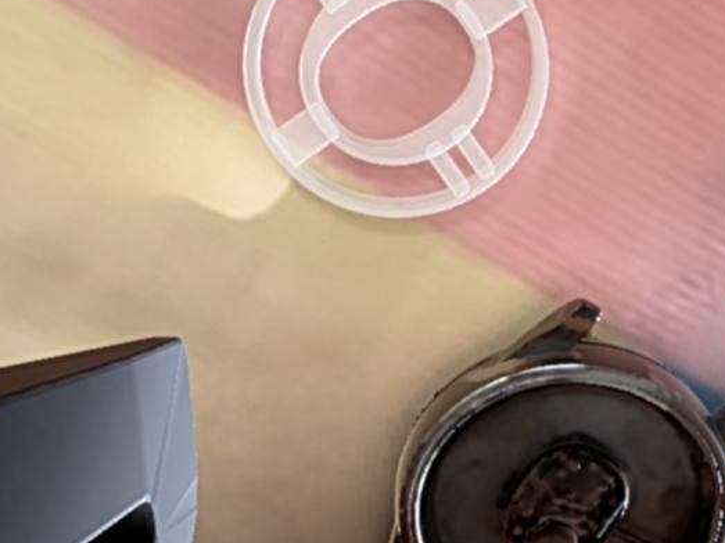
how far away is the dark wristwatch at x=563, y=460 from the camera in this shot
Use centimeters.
about 16.5 cm

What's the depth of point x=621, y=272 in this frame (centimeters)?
about 16.6 cm

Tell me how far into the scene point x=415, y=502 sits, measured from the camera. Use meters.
about 0.168 m

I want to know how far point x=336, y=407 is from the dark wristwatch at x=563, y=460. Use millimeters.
about 31 mm

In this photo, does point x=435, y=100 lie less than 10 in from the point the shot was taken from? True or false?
true

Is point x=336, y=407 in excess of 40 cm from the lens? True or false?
false

